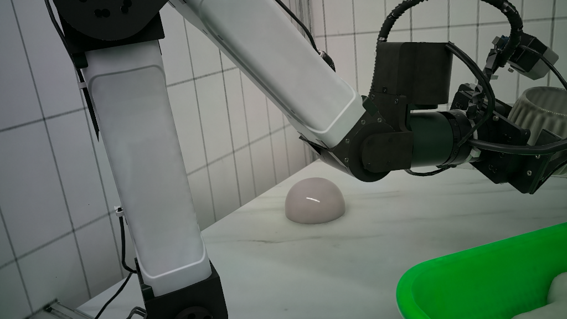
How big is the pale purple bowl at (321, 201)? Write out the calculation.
Real size ≈ 10.8 cm
Opposite edges: (285, 200), (344, 200)
Size in the image = 344 − 285 = 59 px
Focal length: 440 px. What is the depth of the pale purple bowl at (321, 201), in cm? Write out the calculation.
Distance from the camera = focal length × real size / size in the image = 440 × 10.8 / 59 = 80.5 cm
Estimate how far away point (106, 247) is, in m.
0.685
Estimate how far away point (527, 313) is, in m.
0.451
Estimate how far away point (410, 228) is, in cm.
71.8
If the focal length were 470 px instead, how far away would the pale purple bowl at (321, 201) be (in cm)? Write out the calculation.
Distance from the camera = focal length × real size / size in the image = 470 × 10.8 / 59 = 86.0 cm
